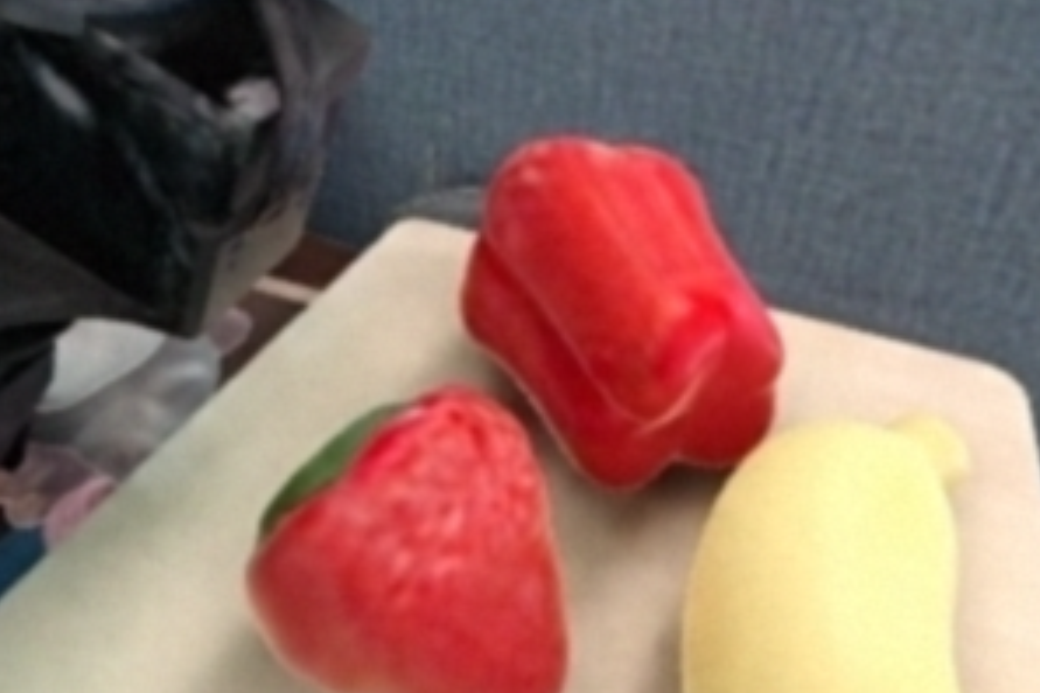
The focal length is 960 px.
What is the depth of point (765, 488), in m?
0.128
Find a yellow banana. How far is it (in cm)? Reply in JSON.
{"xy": [859, 631], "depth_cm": 10.7}
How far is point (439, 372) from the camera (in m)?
0.185
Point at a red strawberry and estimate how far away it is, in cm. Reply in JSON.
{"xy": [390, 610], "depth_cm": 10.4}
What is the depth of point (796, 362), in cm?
19.9
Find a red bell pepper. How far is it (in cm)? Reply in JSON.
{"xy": [621, 393], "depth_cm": 14.5}
